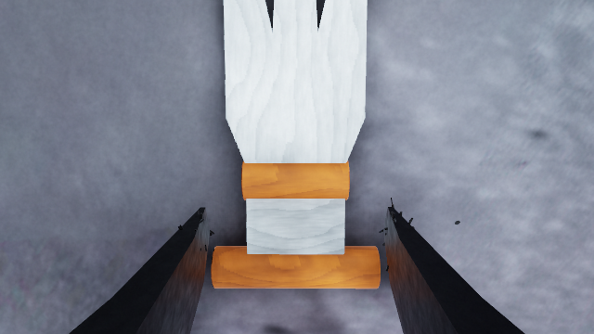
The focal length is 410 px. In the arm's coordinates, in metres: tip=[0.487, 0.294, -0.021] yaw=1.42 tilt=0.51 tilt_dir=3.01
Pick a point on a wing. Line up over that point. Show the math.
Wing: pixel (291, 108)
Going straight down, the gripper lands at: (297, 216)
Gap right in the image ≈ -0.001 m
Gap up in the image ≈ 0.034 m
Image right, in the arm's axes = (cos(yaw), sin(yaw)) = (cos(1.42), sin(1.42)) = (0.150, 0.989)
Image up, in the arm's axes = (-sin(yaw), cos(yaw)) = (-0.989, 0.150)
Move = gap right × image right + gap up × image up = -0.001 × (0.150, 0.989) + 0.034 × (-0.989, 0.150) = (-0.034, 0.004) m
Goal = tip + move = (0.487, 0.294) + (-0.034, 0.004) = (0.453, 0.298) m
Length of the move = √((-0.034)² + 0.004²) = 0.034 m
Already lined up (within 0.02 m)? 0.034 ≥ 0.02, so no
